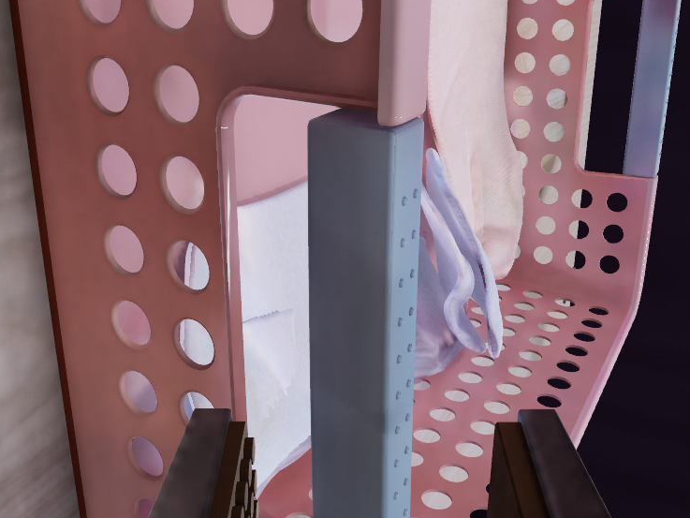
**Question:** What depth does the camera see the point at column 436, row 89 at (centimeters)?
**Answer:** Roughly 32.8 cm

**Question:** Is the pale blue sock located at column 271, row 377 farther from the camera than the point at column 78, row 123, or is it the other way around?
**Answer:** The pale blue sock located at column 271, row 377

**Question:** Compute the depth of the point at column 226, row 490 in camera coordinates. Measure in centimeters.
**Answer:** Roughly 9.0 cm

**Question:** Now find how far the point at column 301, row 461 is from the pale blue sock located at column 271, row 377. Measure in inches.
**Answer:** Roughly 1.9 in

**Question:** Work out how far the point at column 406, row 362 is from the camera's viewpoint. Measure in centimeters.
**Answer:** Roughly 12.3 cm

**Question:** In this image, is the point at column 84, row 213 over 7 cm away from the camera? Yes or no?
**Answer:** Yes

